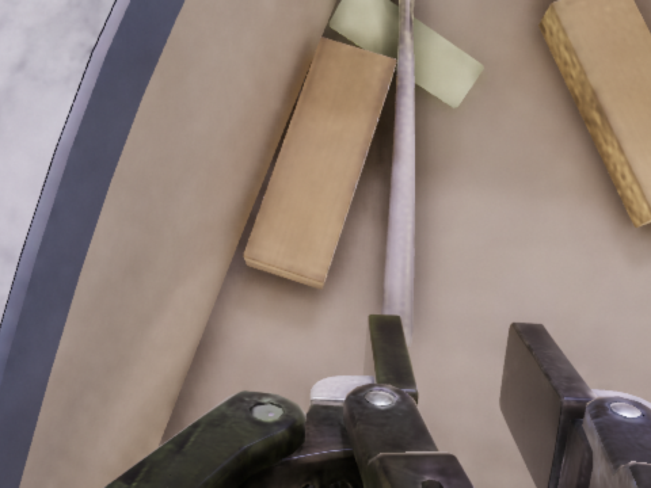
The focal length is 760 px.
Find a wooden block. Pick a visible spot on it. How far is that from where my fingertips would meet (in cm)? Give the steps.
Where the fingertips would meet: at (448, 359), depth ≈ 16.9 cm
Wooden block: at (294, 189), depth ≈ 23.1 cm
Ahead = object depth − fingertip depth = 23.1 − 16.9 = 6.2 cm
Right of the fingertips ≈ -3.4 cm
Down from the fingertips ≈ -4.2 cm
Total distance = √(ahead² + right² + down²) = √(6.2² + (-3.4)² + (-4.2)²) = 8.2 cm
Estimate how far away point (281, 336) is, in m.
0.237
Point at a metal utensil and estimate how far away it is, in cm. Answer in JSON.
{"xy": [402, 209], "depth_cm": 23.9}
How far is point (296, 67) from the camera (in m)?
0.240
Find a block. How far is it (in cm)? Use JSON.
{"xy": [600, 38], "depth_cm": 24.1}
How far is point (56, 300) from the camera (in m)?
0.137
